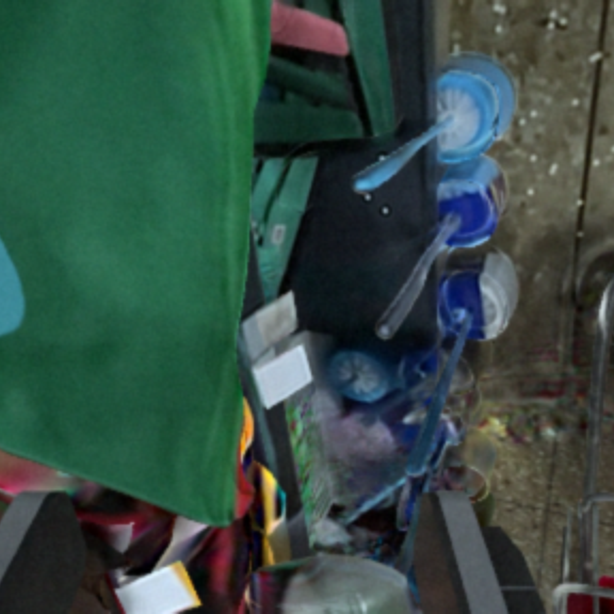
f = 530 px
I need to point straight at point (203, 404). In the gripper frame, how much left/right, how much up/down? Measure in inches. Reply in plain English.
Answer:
You'd move 1.0 inches to the left and 1.7 inches down.
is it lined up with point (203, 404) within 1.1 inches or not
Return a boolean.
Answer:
false
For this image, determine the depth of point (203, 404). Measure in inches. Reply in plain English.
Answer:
7.4 inches from the camera.
